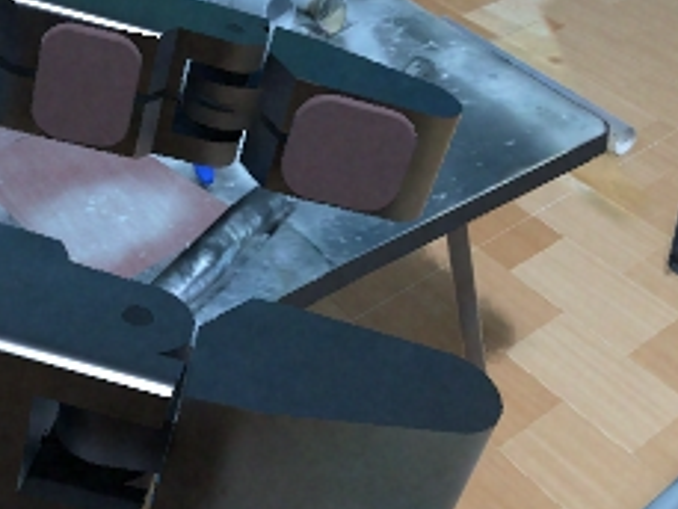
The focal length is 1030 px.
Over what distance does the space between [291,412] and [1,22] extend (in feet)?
0.451

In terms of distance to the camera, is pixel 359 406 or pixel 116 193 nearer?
pixel 359 406

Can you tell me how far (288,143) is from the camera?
0.263 m

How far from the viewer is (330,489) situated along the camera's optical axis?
0.549 ft

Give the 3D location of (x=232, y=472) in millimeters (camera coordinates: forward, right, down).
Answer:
(162, -16, 34)

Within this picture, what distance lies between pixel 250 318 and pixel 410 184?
10.9cm

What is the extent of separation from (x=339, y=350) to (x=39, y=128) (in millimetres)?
120

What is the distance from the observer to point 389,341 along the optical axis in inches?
7.03

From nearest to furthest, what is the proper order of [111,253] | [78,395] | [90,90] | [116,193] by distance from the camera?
1. [78,395]
2. [90,90]
3. [111,253]
4. [116,193]

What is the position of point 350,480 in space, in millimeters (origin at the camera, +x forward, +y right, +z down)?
(167, 2, 37)

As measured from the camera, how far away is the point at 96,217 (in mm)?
613

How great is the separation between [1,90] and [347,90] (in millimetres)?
81

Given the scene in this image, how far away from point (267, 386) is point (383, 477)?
0.025m

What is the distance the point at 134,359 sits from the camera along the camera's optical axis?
155 millimetres

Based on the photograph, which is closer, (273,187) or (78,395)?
(78,395)

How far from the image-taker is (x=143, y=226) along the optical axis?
0.602m

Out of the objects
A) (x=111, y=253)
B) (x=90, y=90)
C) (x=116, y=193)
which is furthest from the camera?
(x=116, y=193)

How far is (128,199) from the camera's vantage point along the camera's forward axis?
0.623m

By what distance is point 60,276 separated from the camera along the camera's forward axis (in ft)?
0.546

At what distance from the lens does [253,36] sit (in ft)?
0.865

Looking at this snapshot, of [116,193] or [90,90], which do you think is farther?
[116,193]

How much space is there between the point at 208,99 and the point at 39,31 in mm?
43

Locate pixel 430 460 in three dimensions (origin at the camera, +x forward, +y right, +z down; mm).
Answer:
(167, 15, 33)
